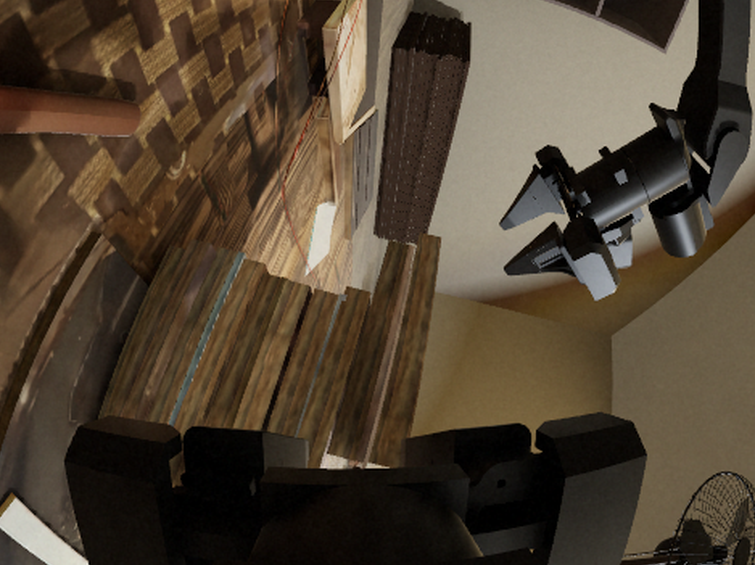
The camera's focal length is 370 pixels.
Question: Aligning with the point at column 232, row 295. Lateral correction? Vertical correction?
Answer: Left by 98 millimetres, then up by 87 millimetres

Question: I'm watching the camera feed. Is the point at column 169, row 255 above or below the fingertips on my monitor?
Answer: Above

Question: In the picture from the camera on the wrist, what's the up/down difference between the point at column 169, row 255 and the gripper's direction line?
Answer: Up by 123 millimetres

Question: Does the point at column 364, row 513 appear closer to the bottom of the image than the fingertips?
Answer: Yes

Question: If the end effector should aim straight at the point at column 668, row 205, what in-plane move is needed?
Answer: Right by 294 millimetres, then up by 164 millimetres

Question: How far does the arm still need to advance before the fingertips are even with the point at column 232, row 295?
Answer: About 108 millimetres

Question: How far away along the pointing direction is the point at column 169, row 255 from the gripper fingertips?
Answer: About 113 millimetres

